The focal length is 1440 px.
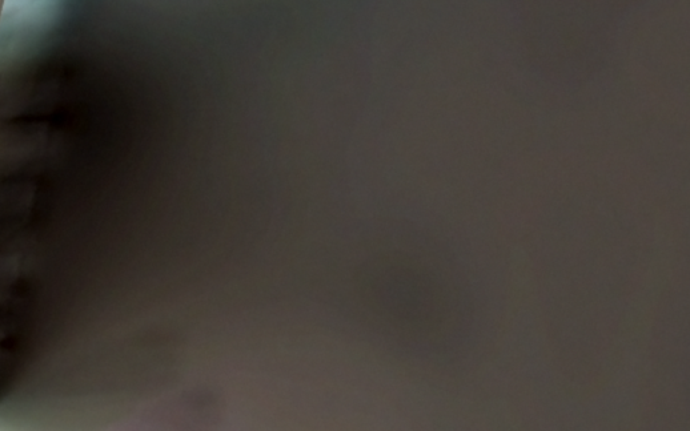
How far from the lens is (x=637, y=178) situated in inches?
13.75

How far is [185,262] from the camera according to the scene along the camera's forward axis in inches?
12.75

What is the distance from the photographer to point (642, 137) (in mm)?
354

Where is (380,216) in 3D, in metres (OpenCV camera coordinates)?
(0.008, 0.000, 0.336)

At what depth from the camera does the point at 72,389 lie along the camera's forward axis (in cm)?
30.7

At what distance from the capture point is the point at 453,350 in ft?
1.06

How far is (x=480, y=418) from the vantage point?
318mm

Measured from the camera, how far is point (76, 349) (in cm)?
31.1

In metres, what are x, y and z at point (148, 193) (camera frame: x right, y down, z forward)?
(-0.045, -0.005, 0.330)

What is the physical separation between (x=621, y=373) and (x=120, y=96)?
0.13 m

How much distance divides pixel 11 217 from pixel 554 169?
0.421 ft

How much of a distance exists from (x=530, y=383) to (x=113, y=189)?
4.11 inches

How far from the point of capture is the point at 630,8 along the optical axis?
0.37 metres

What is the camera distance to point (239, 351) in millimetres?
316

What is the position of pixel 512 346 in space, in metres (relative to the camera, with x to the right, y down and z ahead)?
(0.038, 0.030, 0.326)
